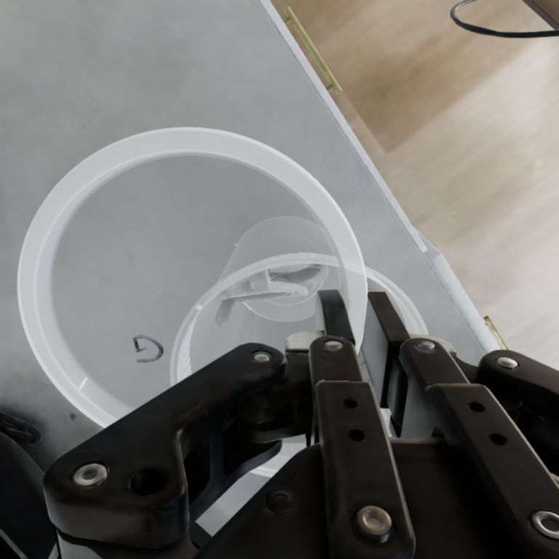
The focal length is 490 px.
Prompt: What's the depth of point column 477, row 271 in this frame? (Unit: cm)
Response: 101.4 cm

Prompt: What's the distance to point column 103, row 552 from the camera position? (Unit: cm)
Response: 7.6 cm

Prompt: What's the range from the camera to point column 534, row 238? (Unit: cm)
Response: 99.0 cm

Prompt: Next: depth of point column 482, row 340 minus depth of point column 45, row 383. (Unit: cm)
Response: 27.9 cm

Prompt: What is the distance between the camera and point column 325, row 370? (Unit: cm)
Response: 11.0 cm

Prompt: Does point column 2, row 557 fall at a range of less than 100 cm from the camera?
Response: Yes

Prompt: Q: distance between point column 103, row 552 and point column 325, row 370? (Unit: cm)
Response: 5.5 cm

